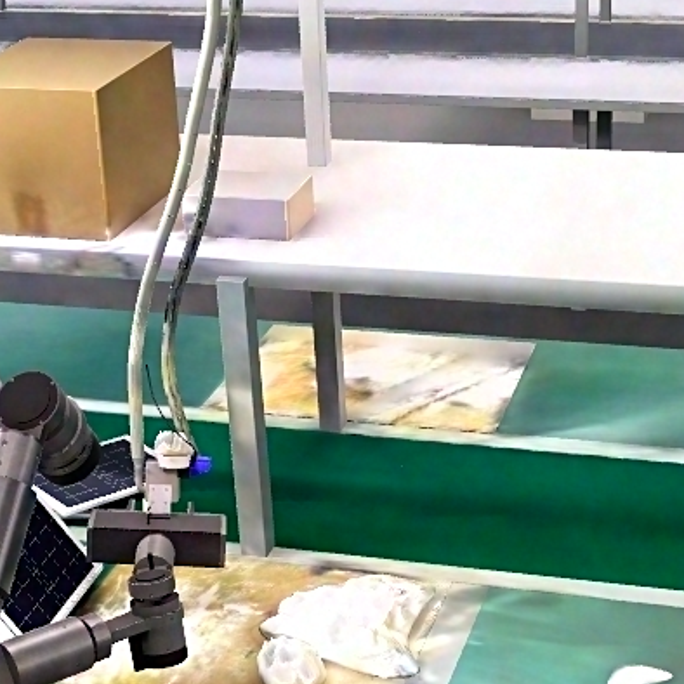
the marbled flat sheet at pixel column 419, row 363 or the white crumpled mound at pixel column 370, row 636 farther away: marbled flat sheet
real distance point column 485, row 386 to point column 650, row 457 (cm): 36
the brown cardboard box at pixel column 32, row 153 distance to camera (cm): 244
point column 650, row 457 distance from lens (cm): 275
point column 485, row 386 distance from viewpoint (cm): 301
